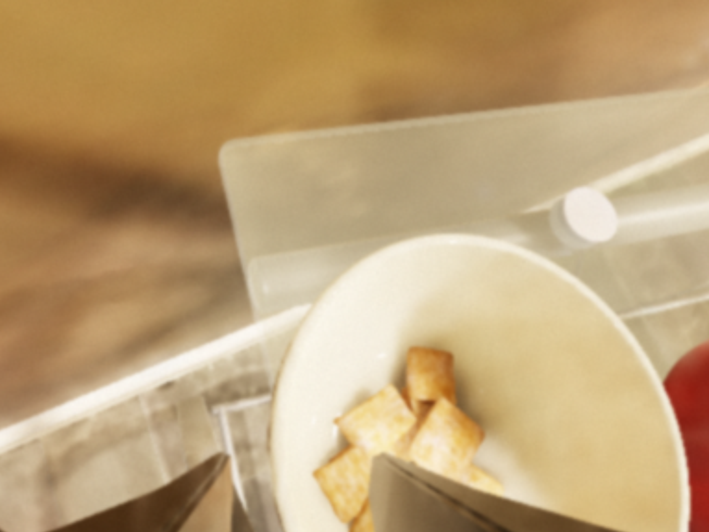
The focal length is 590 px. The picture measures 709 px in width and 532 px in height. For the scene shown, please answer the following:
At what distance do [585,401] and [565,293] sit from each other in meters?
0.038

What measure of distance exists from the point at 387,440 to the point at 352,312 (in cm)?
4.4

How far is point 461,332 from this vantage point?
216mm

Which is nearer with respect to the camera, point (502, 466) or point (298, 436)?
point (298, 436)

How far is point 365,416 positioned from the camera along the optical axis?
20.3cm

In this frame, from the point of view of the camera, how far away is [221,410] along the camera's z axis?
0.863 meters

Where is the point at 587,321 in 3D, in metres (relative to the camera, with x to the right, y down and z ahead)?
(0.068, 0.017, 0.190)

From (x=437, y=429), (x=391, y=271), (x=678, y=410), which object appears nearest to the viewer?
(x=391, y=271)

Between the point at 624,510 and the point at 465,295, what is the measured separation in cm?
7.4

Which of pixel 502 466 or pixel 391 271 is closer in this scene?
pixel 391 271

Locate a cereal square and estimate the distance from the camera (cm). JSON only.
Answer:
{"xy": [454, 432], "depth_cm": 20.6}

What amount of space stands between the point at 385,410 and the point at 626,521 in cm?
7.3

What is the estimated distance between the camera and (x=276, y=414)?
14.4 cm

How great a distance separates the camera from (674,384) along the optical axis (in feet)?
0.809

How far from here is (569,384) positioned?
20.4 centimetres

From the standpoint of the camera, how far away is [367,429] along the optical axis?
0.202 meters

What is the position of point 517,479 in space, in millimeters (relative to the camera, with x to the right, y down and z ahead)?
(53, 71, 212)

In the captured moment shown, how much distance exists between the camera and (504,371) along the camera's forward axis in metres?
0.218
